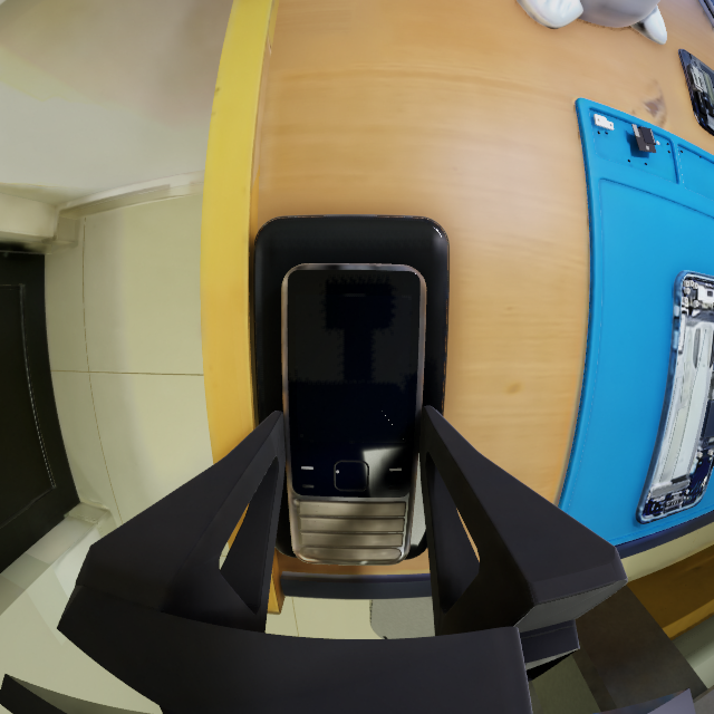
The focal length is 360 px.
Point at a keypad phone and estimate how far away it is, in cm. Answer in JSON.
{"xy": [339, 451], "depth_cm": 11.2}
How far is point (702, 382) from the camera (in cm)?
12.9
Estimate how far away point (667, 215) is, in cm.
11.8
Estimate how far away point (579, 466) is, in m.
0.14
